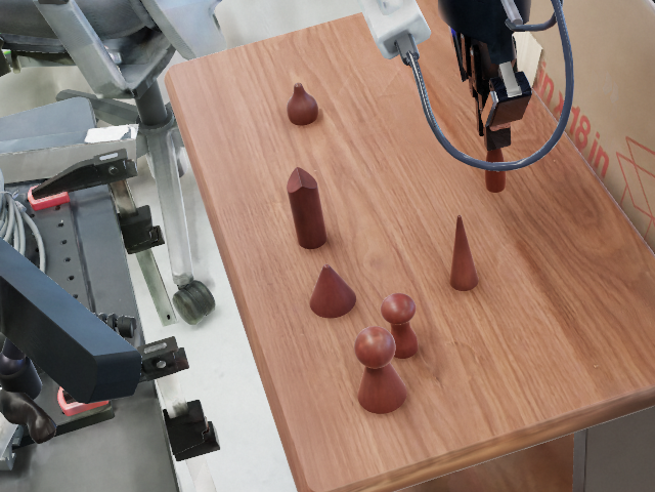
[INFO] depth to the dark red tall thin cone at 466,278: 0.973m
[INFO] measured distance the dark red tall thin cone at 466,278 to the dark red short cone at 339,302: 0.108m
[INFO] real distance the dark red tall cylinder at 302,195 to the dark red large pawn at 370,343: 0.186m
